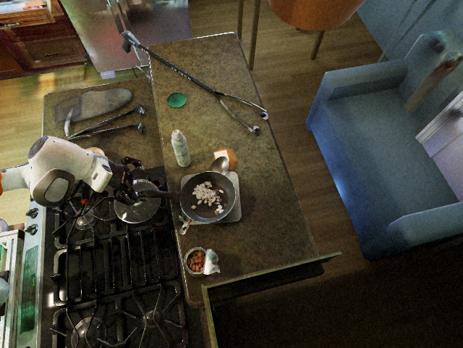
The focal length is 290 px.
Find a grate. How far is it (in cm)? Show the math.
Pixel: (56, 294)
Endpoints: (52, 279), (174, 251)
Apparent size = sqrt((174 - 52)**2 + (279 - 251)**2) = 125 px
Actual size ~ 45.8 cm
Distance = focal length * actual size / apparent size = 290 * 45.8 / 125 = 106.3 cm
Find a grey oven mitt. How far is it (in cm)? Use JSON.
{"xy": [103, 98], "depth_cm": 147.7}
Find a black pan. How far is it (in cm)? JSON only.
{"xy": [187, 201], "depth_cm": 107.7}
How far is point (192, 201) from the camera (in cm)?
108.2
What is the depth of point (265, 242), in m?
1.029
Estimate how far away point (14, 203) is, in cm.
221.9
